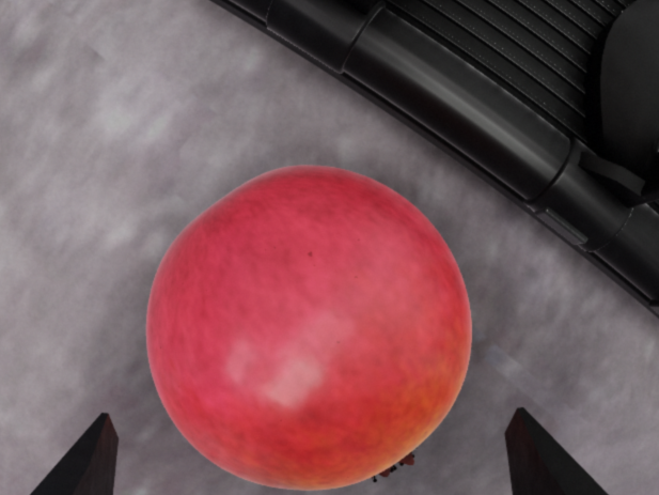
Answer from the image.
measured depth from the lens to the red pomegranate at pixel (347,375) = 93 millimeters
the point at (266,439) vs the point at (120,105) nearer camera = the point at (266,439)
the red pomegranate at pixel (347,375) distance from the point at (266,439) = 20 millimeters
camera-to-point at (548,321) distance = 177 millimeters
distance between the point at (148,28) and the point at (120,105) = 30 millimeters
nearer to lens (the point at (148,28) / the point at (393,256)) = the point at (393,256)
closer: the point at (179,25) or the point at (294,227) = the point at (294,227)
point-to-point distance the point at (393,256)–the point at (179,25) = 123 millimeters
